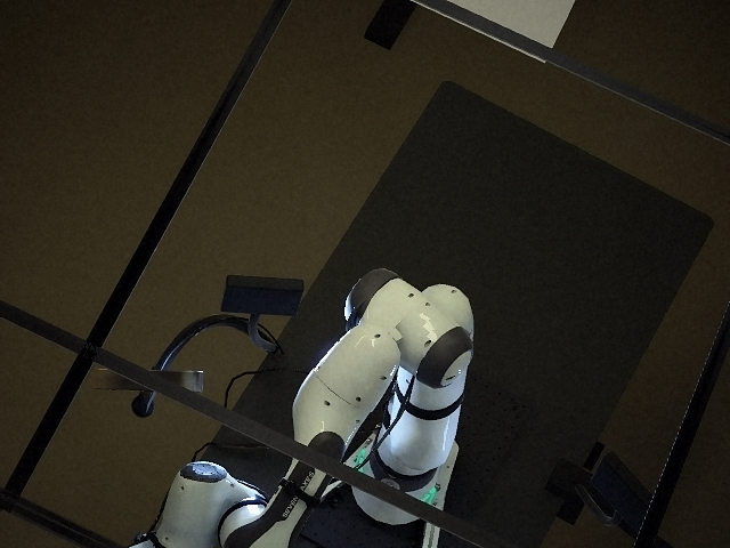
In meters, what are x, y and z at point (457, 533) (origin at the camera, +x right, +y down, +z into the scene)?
(0.096, 0.267, 2.760)

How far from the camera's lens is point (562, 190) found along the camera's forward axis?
16.983ft

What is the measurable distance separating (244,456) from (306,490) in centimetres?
74.5

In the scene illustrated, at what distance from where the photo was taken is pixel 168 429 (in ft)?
19.002

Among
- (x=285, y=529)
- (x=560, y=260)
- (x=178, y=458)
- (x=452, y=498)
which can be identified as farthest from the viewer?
(x=178, y=458)

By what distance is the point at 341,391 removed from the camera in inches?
159.22

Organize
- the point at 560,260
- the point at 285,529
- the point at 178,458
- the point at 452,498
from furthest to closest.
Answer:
the point at 178,458
the point at 560,260
the point at 452,498
the point at 285,529

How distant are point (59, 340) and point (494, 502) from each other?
2.103m

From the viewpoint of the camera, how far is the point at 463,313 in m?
4.204

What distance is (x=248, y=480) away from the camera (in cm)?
474.4

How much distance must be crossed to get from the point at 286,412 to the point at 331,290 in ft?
0.903

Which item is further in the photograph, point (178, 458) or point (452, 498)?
point (178, 458)

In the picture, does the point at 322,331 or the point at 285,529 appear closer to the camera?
the point at 285,529

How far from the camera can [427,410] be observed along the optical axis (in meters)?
4.344

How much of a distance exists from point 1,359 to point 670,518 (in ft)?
4.922

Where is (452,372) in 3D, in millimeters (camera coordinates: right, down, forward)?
(133, 151, 4099)

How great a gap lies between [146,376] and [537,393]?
2.209 metres

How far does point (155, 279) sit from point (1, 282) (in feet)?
1.119

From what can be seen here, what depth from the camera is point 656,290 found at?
509.2cm

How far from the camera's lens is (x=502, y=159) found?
17.029 feet

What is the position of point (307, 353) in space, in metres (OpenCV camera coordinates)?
(-0.105, 0.145, 4.897)

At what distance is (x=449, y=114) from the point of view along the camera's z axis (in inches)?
205.70

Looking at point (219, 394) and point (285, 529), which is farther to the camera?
point (219, 394)
